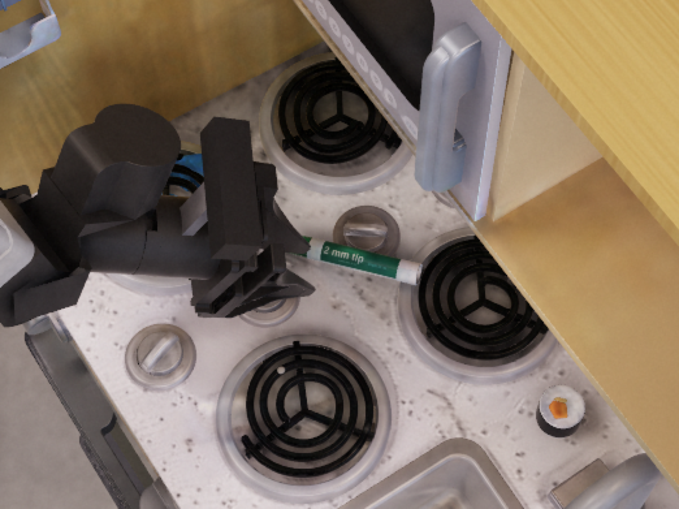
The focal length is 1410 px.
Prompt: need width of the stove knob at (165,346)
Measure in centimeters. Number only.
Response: 3.5

